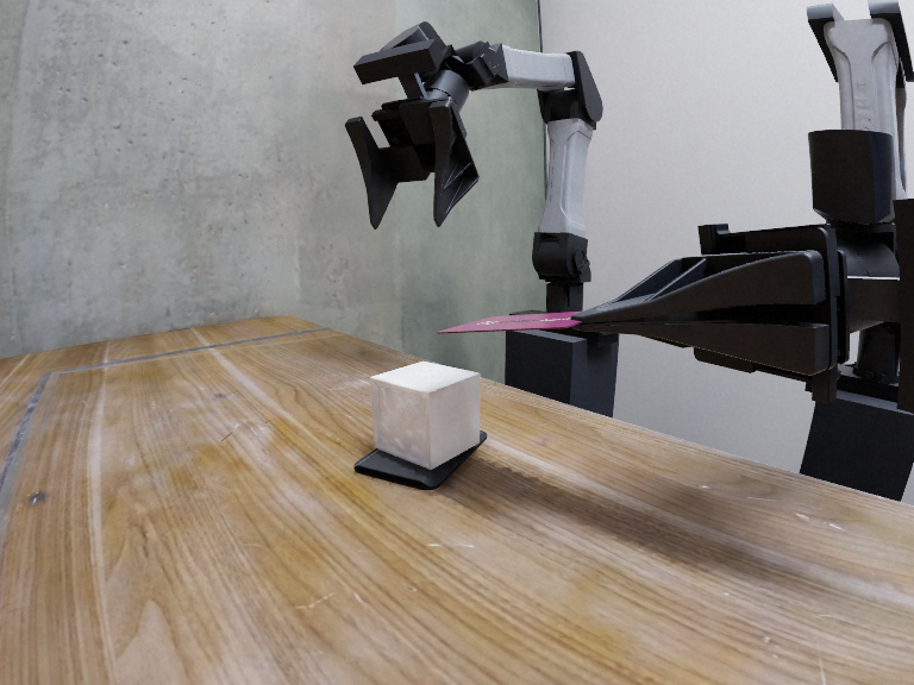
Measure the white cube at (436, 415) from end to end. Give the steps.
Real span ≈ 7.4 cm
Endpoints: (372, 414), (479, 416)
Apparent span = √((479 - 372)² + (416 - 414)²) = 107 px
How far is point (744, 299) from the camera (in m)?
0.181
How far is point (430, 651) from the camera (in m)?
0.158
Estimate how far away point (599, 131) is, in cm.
124.6
